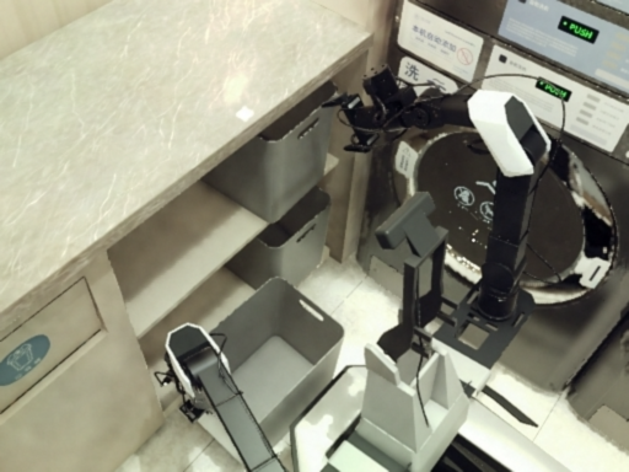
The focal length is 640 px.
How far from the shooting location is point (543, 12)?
3.664ft

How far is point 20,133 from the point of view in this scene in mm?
1174

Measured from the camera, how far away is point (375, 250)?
1.908 m

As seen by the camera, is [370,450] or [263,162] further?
[263,162]

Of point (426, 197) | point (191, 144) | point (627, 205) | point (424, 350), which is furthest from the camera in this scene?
point (627, 205)

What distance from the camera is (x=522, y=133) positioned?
3.599 ft

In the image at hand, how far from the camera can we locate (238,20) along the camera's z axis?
1.421 metres

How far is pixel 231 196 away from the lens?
64.04 inches

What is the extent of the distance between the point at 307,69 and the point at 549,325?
87.3cm

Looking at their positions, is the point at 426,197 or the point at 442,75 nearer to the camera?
the point at 426,197

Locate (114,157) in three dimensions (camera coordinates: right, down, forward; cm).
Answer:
(-35.5, -13.9, 114.6)

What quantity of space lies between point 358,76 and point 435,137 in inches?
9.18

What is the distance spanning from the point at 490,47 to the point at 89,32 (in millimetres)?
831

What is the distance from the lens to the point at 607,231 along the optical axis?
4.346 feet

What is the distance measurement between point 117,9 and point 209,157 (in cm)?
51.2

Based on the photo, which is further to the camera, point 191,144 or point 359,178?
point 359,178

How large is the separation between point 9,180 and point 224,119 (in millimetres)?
391

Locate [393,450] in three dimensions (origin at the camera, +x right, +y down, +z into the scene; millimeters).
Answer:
(147, 398, 1195)

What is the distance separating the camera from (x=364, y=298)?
200.8cm

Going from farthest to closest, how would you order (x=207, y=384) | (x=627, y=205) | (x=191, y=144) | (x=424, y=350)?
(x=627, y=205) > (x=191, y=144) > (x=207, y=384) > (x=424, y=350)

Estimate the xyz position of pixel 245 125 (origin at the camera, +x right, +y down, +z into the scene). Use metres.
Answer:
(-0.130, -0.207, 1.211)

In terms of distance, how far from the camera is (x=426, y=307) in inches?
42.55

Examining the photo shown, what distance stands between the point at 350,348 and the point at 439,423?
707 millimetres
